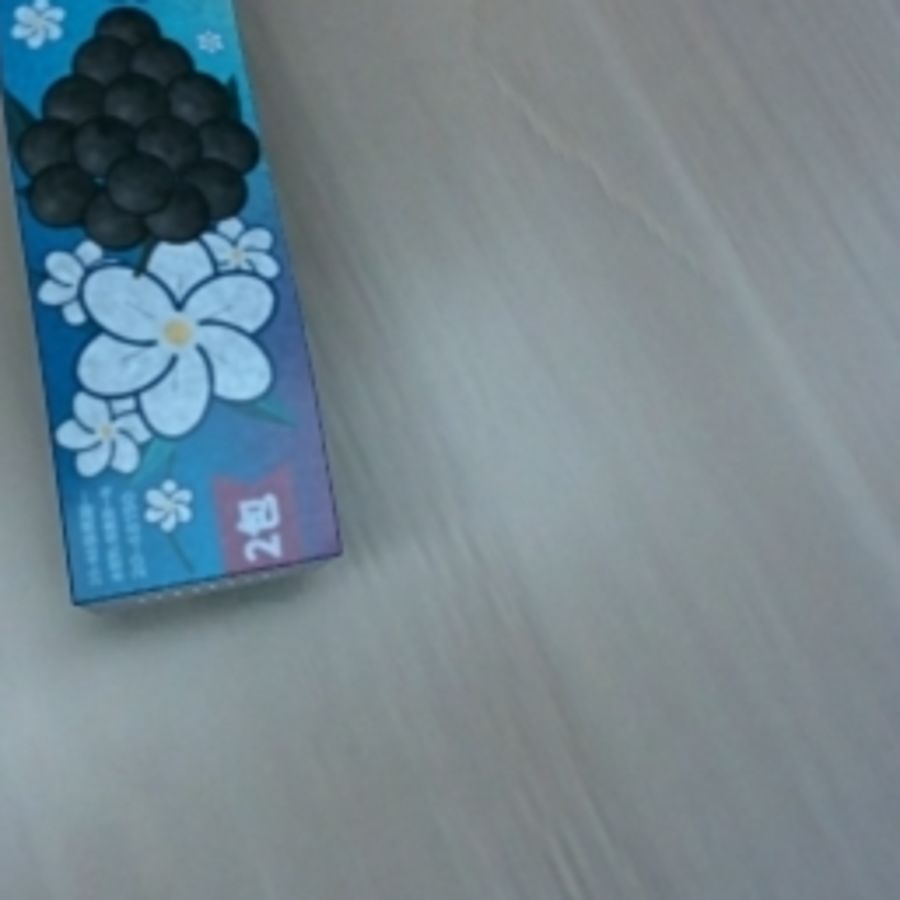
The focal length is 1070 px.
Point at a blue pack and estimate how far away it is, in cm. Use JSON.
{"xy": [190, 432], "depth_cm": 21.8}
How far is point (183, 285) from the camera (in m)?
0.225
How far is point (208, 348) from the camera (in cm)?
22.3
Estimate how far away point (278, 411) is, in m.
0.222
